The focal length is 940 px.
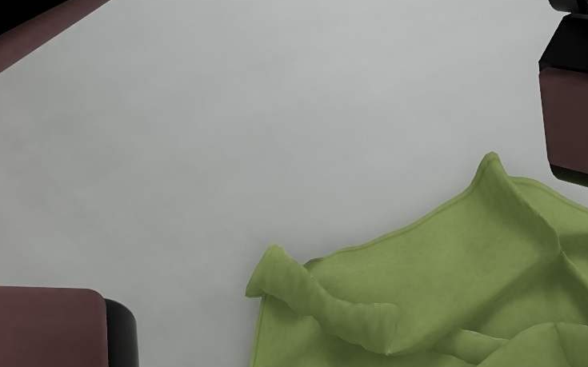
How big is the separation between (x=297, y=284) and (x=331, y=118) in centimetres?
7.1

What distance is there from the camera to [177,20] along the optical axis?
281 millimetres

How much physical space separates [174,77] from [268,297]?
83 mm

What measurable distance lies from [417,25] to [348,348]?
11.3 centimetres

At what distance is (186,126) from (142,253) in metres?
0.041

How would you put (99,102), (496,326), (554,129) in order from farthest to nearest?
(99,102) > (496,326) > (554,129)

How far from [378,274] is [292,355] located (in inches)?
1.07

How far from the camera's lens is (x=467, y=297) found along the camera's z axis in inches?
8.36

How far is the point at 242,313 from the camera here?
23.0 centimetres

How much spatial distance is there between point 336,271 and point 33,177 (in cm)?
8.8

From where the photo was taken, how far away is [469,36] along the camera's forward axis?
0.918 ft

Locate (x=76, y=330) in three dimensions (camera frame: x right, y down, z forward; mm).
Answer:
(-31, 21, 137)

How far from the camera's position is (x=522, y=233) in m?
0.219

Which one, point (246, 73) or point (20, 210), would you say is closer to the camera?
point (20, 210)

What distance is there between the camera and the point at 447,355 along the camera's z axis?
0.212m

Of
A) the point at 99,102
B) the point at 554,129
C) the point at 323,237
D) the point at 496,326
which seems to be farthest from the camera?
the point at 99,102

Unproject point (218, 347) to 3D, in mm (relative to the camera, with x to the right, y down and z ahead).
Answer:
(-18, 39, 225)

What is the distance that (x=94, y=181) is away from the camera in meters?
0.250

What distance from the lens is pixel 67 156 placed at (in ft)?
0.833

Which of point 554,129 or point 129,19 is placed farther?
point 129,19

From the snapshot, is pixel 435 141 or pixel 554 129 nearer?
pixel 554 129

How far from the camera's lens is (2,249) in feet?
0.783

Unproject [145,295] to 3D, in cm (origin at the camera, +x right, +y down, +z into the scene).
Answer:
(-3.6, 2.7, 23.2)
